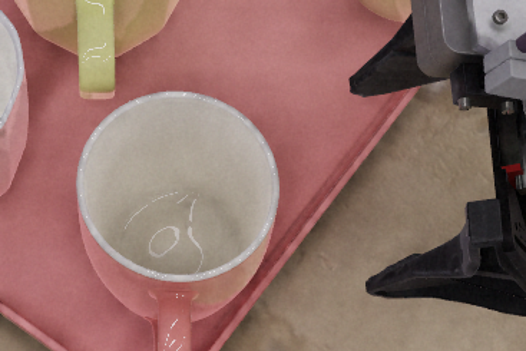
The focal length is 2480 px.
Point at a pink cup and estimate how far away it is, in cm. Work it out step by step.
Position in the image: (145, 218)
Edge pixels: (116, 297), (232, 106)
Apparent span = sqrt((232 - 116)**2 + (297 - 106)**2) = 223 px
Actual span ~ 9.5 cm
Depth = focal length * actual span / apparent span = 2480 * 9.5 / 223 = 105.7 cm
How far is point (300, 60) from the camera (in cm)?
114.3
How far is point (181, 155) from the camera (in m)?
1.08
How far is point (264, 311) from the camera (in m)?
1.11
